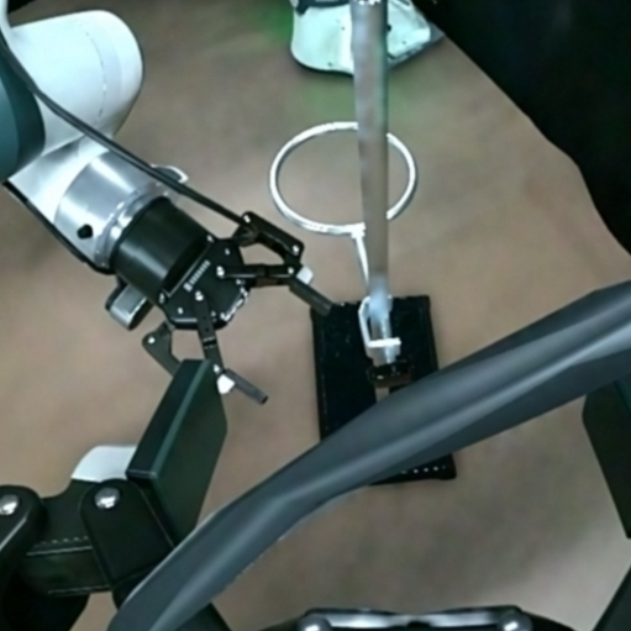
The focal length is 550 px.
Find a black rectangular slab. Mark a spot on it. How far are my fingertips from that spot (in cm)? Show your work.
Where the fingertips would meet: at (403, 368), depth ~ 13.5 cm
Black rectangular slab: at (403, 341), depth ~ 57.8 cm
Ahead = object depth - fingertip depth = 57.8 - 13.5 = 44.3 cm
Right of the fingertips ~ 0.9 cm
Down from the fingertips ~ 3.2 cm
Total distance = sqrt(ahead**2 + right**2 + down**2) = sqrt(44.3**2 + 0.9**2 + 3.2**2) = 44.4 cm
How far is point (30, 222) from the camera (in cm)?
68.2
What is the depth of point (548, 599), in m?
0.473
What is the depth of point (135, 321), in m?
0.460
